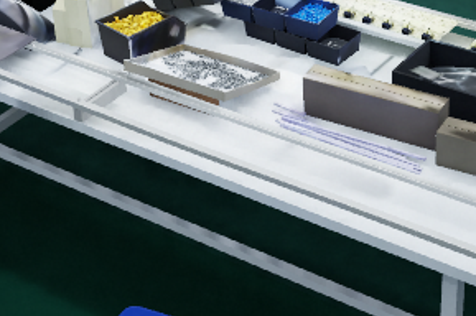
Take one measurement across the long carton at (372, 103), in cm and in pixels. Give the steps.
Physical size ≈ 14.1 cm
Edges: (365, 131), (379, 80)
Size in pixels = √((379 - 365)² + (131 - 80)²) = 53 px
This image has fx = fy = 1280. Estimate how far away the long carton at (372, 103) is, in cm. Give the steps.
Distance from the camera = focal length · physical size / size in pixels = 1280 · 14.1 / 53 = 340.5 cm
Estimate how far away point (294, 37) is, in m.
3.710
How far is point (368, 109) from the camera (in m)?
3.317
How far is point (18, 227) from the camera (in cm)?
424.9
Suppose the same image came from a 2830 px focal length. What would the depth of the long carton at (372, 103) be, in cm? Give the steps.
Distance from the camera = focal length · physical size / size in pixels = 2830 · 14.1 / 53 = 752.9 cm
